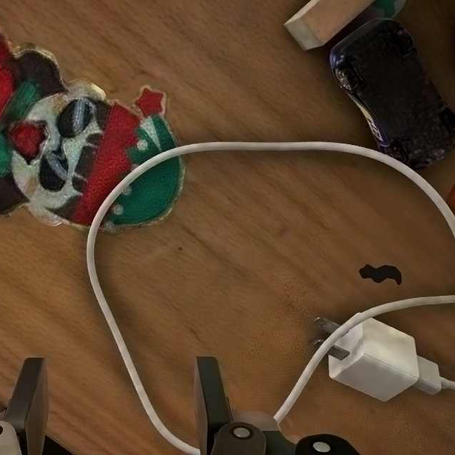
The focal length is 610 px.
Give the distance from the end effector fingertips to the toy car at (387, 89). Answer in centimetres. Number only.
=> 15.9
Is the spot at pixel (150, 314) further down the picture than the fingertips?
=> no
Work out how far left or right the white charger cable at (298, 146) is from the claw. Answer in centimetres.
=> 7.6 right
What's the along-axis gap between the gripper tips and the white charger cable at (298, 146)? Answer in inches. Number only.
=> 3.7
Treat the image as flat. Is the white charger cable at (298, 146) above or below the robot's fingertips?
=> above
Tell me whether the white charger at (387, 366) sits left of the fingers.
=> no
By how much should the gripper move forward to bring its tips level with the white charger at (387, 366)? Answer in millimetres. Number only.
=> 57
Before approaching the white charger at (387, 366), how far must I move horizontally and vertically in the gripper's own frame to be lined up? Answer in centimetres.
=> 11.2 right / 2.9 down
